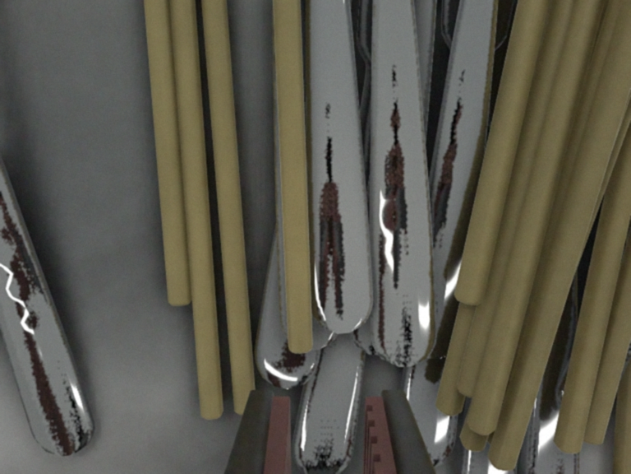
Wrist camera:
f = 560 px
the silver utensil at (327,143) camera distance ... 0.128 meters.
the point at (347,314) distance to camera ... 0.140 meters.
the point at (412,320) camera distance ... 0.143 meters.
the silver utensil at (327,143) / the tan chopstick at (292,241) distance ... 0.024 meters.
the tan chopstick at (292,241) distance from lens ... 0.132 meters.
